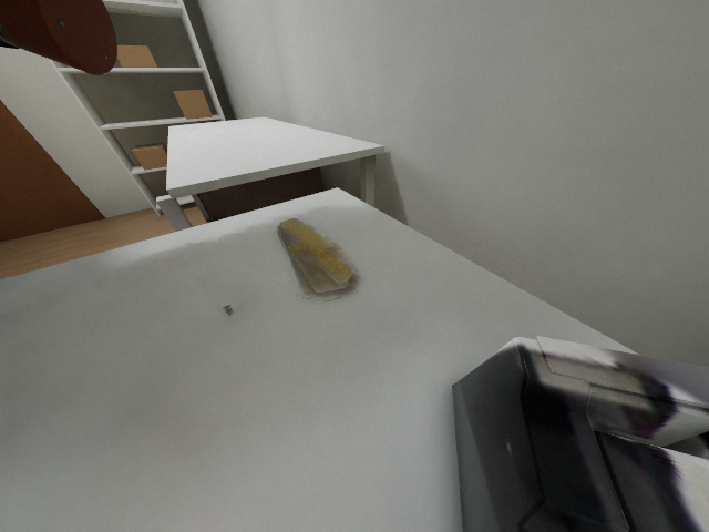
In this picture, how far from the camera is the translucent yellow-brown scrap at pixel (330,258)?

approximately 199 mm

Estimate the depth separation of the spot at pixel (286,175) relative to the spot at pixel (248,283).

approximately 725 mm

Which one is more in the foreground, the spot at pixel (458,84) or the spot at pixel (59,273)?

the spot at pixel (59,273)

quick q: the spot at pixel (346,157) farther from cam than the spot at pixel (551,101)?

yes

What is the distance between the camera and the spot at pixel (694,195)?

approximately 263 mm

